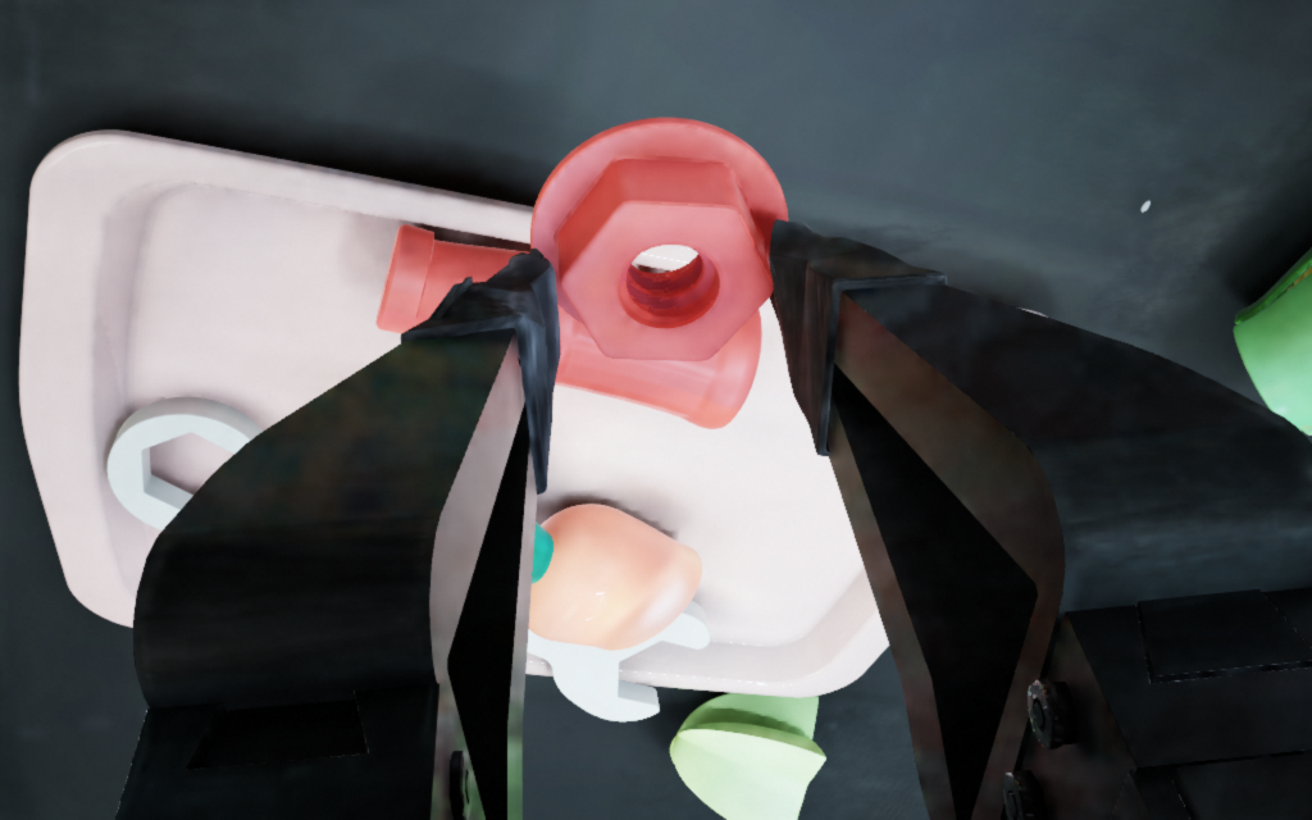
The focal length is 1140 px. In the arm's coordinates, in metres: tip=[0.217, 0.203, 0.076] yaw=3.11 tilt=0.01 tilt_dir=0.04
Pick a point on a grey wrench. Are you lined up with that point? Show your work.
Grey wrench: pixel (205, 414)
Where the gripper would land: (623, 5)
Error right in the image ≈ -0.096 m
Error up in the image ≈ -0.082 m
Image right, in the arm's axes = (cos(yaw), sin(yaw)) = (cos(3.11), sin(3.11)) = (-1.000, 0.032)
Image up, in the arm's axes = (-sin(yaw), cos(yaw)) = (-0.032, -1.000)
Move = error right × image right + error up × image up = -0.096 × (-1.000, 0.032) + (-0.082) × (-0.032, -1.000) = (0.099, 0.079) m
Target = tip + move = (0.217, 0.203) + (0.099, 0.079) = (0.316, 0.282) m
Length of the move = √(0.099² + 0.079²) = 0.127 m
Lined up (within 0.02 m)? 0.127 ≥ 0.02, so no
